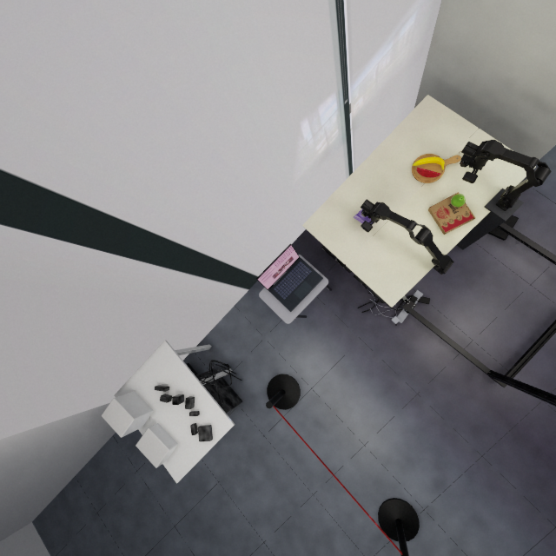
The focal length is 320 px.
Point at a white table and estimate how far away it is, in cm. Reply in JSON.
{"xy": [170, 383], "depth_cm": 234.4}
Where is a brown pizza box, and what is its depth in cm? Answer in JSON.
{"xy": [448, 220], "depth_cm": 186.9}
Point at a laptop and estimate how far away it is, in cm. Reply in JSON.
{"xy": [297, 278], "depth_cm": 221.7}
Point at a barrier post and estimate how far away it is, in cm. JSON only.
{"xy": [288, 393], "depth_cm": 275.4}
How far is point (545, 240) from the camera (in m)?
2.449
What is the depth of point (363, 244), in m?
2.017
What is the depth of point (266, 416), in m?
2.813
